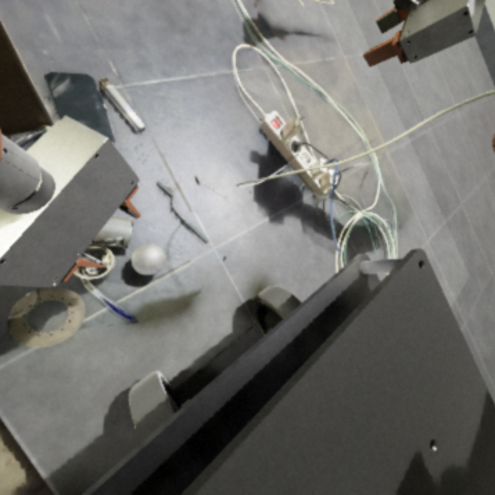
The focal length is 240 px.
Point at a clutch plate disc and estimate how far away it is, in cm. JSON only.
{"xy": [17, 316], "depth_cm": 38.6}
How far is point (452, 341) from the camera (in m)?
0.32
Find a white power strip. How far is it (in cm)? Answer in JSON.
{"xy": [273, 135], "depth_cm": 66.8}
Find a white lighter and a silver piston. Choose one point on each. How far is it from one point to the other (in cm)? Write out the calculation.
White lighter: pixel (115, 99), depth ≈ 49.1 cm
Silver piston: pixel (150, 265), depth ≈ 43.3 cm
Gap across the image ≈ 34.3 cm
Depth gap = 49.1 − 43.3 = 5.8 cm
Total distance = √(gap across the image² + depth gap²) = √(34.3² + 5.8²) = 34.8 cm
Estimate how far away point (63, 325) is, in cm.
41.0
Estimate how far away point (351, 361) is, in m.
0.23
